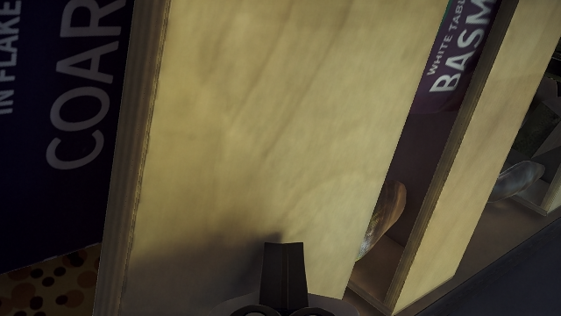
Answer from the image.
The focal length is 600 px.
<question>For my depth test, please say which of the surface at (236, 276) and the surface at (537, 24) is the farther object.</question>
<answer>surface at (537, 24)</answer>
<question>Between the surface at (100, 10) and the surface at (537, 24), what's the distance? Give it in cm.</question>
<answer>34.9</answer>
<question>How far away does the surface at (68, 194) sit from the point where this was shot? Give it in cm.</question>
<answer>16.6</answer>
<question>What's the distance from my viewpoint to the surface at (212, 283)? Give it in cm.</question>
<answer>16.2</answer>
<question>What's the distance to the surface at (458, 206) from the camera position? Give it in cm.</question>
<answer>46.9</answer>
